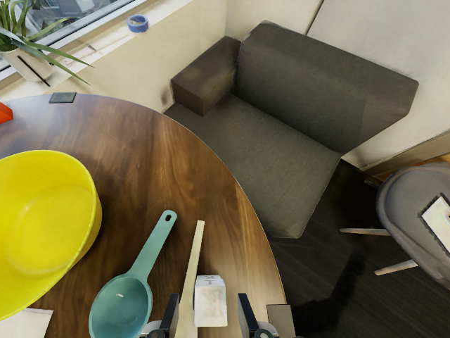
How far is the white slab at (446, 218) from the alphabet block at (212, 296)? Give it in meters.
I'd say 1.332 meters.
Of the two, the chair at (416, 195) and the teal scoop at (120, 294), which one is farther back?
I think the chair.
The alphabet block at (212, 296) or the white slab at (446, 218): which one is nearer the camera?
Looks like the alphabet block.
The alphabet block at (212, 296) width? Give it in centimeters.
My estimate is 3.0 centimeters.
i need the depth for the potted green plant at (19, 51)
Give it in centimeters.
Close to 51.6 centimeters.
